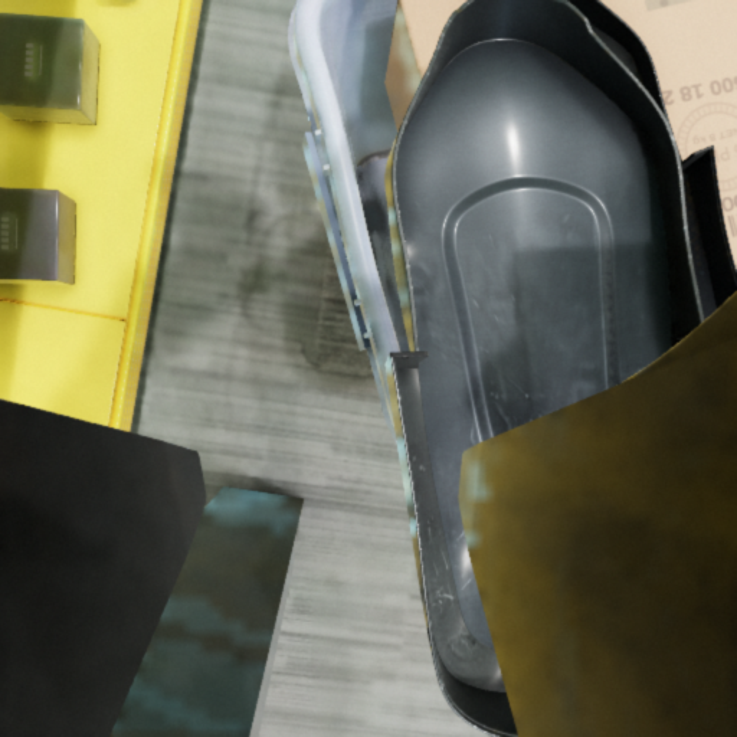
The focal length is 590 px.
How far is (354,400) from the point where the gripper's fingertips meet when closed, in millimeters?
919

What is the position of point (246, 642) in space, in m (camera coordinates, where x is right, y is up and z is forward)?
(-0.102, -0.230, 0.492)

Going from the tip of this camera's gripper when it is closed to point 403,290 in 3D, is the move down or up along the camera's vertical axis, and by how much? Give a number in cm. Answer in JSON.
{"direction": "up", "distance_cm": 5.4}

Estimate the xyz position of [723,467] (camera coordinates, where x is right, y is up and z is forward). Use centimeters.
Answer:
(2.0, -0.6, 3.3)

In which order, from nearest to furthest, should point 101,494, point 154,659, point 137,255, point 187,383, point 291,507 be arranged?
point 101,494, point 154,659, point 137,255, point 291,507, point 187,383

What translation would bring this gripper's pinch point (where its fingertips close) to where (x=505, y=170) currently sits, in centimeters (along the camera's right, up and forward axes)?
(7.2, 11.4, 17.0)

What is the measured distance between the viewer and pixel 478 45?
288mm

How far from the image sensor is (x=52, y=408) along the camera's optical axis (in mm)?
776

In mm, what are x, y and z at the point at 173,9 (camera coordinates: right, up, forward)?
(-259, 477, 780)

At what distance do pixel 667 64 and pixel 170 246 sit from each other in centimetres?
79.7

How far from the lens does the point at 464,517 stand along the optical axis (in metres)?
0.105

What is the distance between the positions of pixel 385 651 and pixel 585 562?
109.5 cm

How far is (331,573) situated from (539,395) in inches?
33.24

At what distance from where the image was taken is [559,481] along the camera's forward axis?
58mm

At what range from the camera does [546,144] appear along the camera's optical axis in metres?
0.279

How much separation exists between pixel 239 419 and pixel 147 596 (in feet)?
3.127

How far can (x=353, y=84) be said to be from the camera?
0.643 m

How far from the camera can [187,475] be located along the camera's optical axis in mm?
100

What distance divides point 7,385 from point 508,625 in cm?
85.4

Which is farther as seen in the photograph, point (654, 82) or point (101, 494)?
point (654, 82)

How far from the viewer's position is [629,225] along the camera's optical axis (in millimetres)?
272

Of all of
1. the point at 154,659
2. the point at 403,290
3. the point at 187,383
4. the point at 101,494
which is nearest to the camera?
the point at 101,494

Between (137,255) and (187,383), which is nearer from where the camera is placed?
(137,255)

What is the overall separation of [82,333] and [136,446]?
782mm

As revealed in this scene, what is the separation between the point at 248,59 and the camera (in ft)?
3.312

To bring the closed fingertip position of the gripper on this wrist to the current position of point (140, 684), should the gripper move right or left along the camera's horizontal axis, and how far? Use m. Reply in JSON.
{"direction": "left", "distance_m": 0.152}

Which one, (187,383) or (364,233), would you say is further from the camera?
(187,383)
